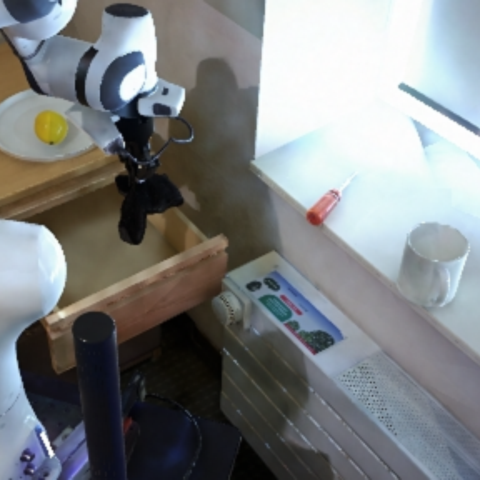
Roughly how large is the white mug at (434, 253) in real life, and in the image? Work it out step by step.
Physical size ~ 13.3 cm
Endpoints: (421, 306), (442, 223)
Apparent size = sqrt((442 - 421)**2 + (306 - 223)**2) = 86 px
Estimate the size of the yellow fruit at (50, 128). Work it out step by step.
Physical size ~ 7.1 cm
Endpoints: (37, 115), (62, 139)
Apparent size = sqrt((62 - 37)**2 + (139 - 115)**2) = 35 px
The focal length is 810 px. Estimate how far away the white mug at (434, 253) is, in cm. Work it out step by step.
Depth = focal length * physical size / apparent size = 810 * 13.3 / 86 = 125.3 cm
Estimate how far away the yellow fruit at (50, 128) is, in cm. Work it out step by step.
Depth = focal length * physical size / apparent size = 810 * 7.1 / 35 = 164.3 cm
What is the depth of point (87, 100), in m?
1.241
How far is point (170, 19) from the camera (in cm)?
164.2
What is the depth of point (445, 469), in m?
1.251
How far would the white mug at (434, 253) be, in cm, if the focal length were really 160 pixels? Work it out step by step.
Depth = focal length * physical size / apparent size = 160 * 13.3 / 86 = 24.7 cm
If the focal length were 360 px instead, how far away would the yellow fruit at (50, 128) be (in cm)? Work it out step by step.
Depth = focal length * physical size / apparent size = 360 * 7.1 / 35 = 73.0 cm
